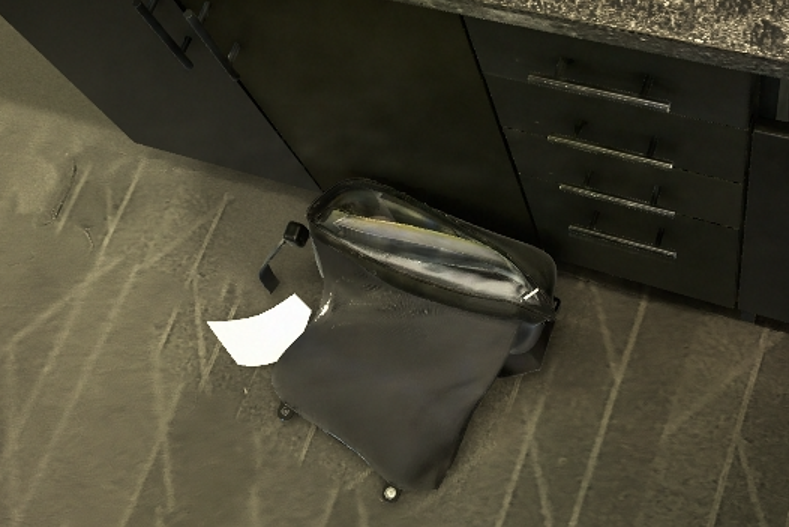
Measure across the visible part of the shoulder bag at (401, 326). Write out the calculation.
Physical size ≈ 40.8 cm
Edge pixels: (283, 234), (487, 393)
Size in the image = √((487 − 283)² + (393 − 234)²) = 259 px
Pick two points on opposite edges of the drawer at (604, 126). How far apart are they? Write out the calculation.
Physical size ≈ 30.9 cm
Edge pixels: (496, 110), (749, 149)
Size in the image = √((749 − 496)² + (149 − 110)²) = 256 px
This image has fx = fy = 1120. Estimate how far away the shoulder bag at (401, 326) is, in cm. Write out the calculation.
Distance = focal length × physical size ÷ size in the image = 1120 × 40.8 ÷ 259 = 176.4 cm
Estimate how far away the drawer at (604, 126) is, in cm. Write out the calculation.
Distance = focal length × physical size ÷ size in the image = 1120 × 30.9 ÷ 256 = 135.2 cm
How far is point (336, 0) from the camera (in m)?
1.252
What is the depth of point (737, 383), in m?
1.769
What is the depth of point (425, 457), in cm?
183.2
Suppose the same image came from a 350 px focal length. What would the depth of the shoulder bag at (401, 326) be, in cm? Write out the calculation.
Distance = focal length × physical size ÷ size in the image = 350 × 40.8 ÷ 259 = 55.1 cm
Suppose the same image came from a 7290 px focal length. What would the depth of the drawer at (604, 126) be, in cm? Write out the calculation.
Distance = focal length × physical size ÷ size in the image = 7290 × 30.9 ÷ 256 = 879.9 cm
